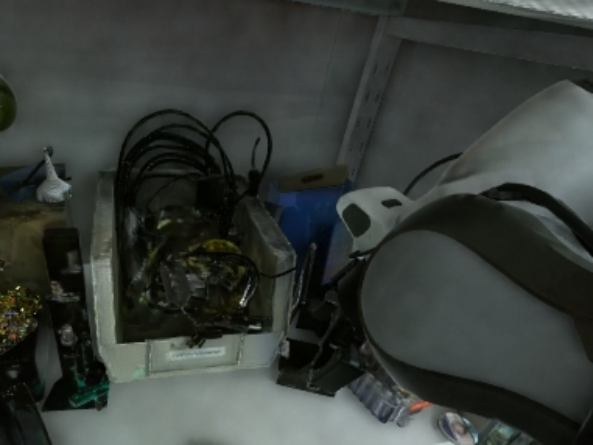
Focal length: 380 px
depth from camera for the point at (x=101, y=385)
Measure in centimeters.
34.0 cm
Guess how far the point at (x=562, y=170) is from the lens. Measure in centimeters.
24.0 cm
What's the camera's distance to the point at (x=472, y=223)? Measure in centimeters.
17.5 cm
